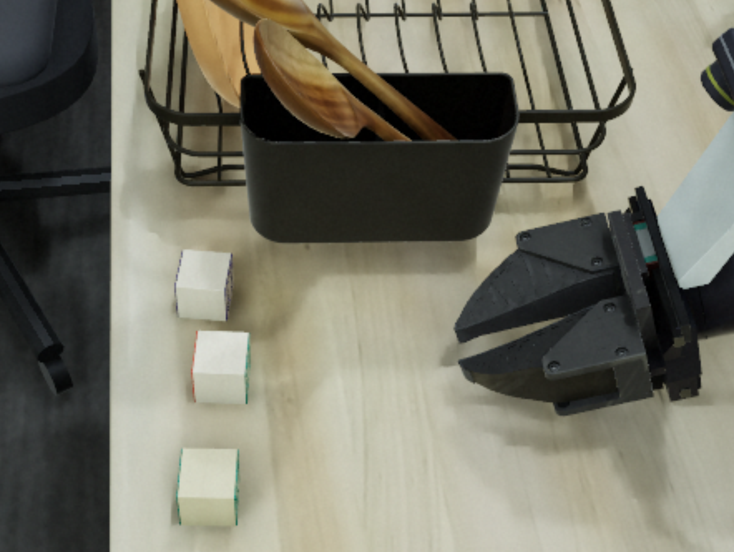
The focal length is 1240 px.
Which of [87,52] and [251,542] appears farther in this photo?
[87,52]

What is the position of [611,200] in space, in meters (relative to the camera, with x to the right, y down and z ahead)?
(0.162, -0.050, 0.823)

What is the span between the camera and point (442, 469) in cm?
68.4

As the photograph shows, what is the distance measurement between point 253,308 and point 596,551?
0.245 m

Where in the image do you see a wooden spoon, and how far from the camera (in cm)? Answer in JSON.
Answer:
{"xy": [279, 52], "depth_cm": 60.9}

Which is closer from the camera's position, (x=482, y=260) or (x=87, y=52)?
(x=482, y=260)

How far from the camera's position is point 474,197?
0.709 metres

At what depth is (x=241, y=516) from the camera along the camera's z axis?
25.95 inches

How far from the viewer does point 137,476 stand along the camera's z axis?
0.671 meters

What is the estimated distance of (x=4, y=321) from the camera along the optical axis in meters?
1.794

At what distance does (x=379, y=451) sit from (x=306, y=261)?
143mm

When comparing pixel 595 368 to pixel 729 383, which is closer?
pixel 595 368

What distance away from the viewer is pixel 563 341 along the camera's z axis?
0.644 m

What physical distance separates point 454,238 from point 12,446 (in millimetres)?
1088

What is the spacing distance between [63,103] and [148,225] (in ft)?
2.392

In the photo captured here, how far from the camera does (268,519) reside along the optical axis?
659mm

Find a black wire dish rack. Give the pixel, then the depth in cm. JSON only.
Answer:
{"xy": [603, 117], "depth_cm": 73.6}

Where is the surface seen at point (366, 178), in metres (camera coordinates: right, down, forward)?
(0.000, -0.054, 0.689)

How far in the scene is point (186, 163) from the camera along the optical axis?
826 millimetres

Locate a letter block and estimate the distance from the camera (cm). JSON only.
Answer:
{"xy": [211, 356], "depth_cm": 68.8}
